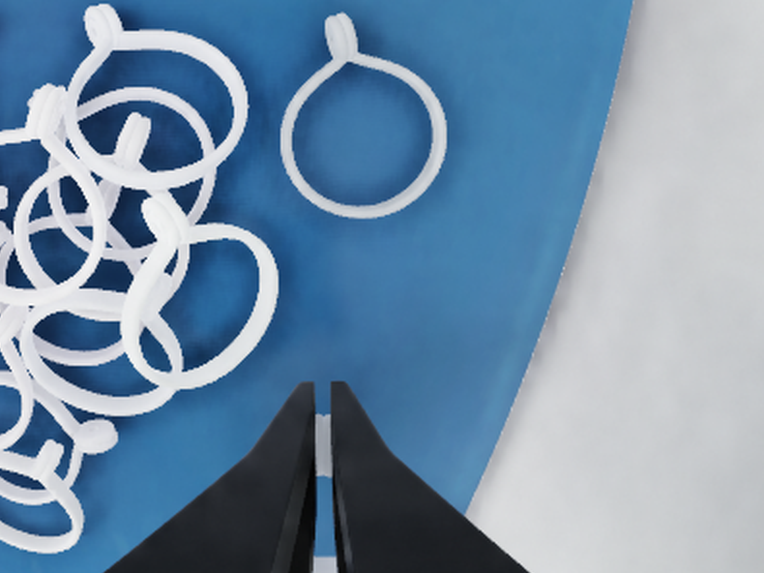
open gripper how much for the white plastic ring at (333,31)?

43 mm

